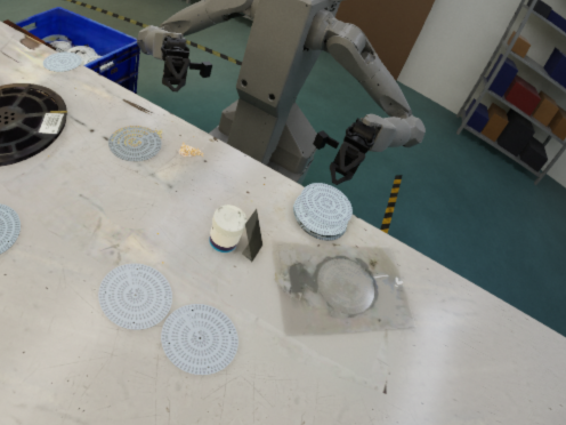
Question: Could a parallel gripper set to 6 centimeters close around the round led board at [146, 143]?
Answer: No

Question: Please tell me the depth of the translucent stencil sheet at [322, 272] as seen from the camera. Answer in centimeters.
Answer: 72.3

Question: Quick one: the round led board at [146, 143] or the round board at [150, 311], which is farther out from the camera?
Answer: round led board

